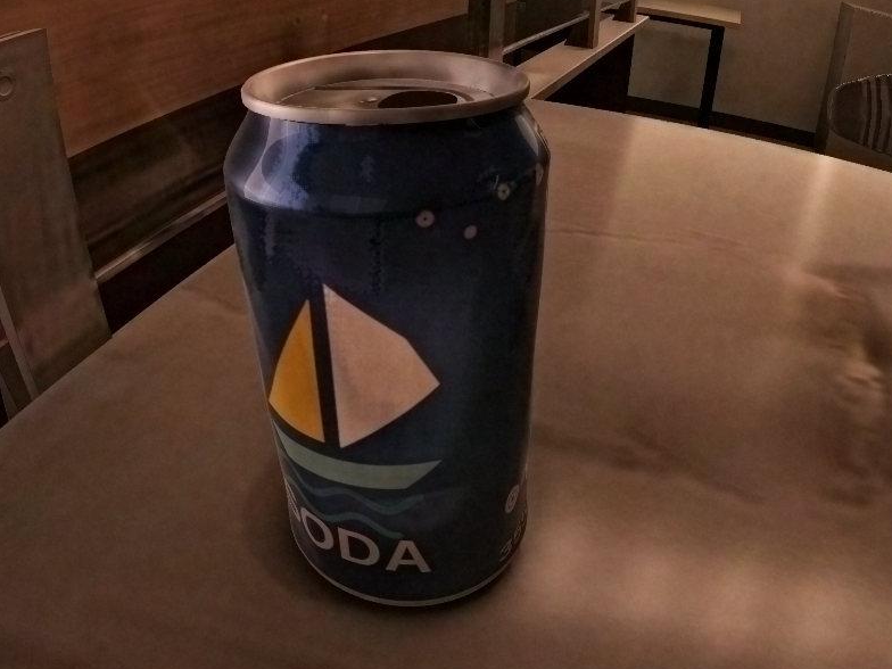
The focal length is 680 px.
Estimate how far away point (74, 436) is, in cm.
19.7
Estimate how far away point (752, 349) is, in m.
0.269
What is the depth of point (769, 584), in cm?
17.2
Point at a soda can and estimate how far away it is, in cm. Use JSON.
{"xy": [363, 289], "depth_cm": 10.9}
